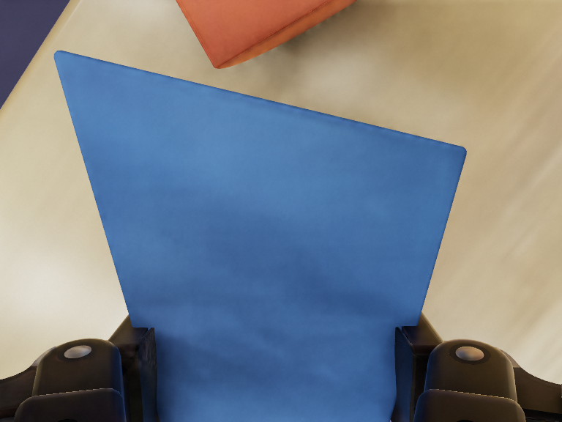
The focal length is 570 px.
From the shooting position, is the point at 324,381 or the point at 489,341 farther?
the point at 489,341

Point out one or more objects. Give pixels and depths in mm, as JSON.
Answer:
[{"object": "blue triangular block", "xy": [283, 280], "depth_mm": 105}]

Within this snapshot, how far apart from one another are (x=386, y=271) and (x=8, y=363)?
18.2cm

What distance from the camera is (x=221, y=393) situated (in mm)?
108

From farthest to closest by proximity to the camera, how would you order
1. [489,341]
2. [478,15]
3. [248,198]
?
[489,341] > [478,15] > [248,198]

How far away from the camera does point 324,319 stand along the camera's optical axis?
0.106 meters

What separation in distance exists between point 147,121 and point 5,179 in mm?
138

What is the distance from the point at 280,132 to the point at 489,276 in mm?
147

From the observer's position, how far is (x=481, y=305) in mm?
219

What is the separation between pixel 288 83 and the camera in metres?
0.205

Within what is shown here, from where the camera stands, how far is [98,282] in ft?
0.720

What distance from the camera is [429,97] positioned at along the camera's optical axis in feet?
0.674

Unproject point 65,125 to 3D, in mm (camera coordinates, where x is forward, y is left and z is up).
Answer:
(209, 78, 31)

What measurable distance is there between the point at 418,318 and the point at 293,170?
0.036 metres

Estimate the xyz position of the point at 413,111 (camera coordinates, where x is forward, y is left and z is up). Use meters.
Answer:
(0.206, -0.048, 0.036)

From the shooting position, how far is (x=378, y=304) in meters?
0.105

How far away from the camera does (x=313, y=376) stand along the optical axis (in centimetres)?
10.8

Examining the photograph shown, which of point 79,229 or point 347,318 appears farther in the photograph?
point 79,229
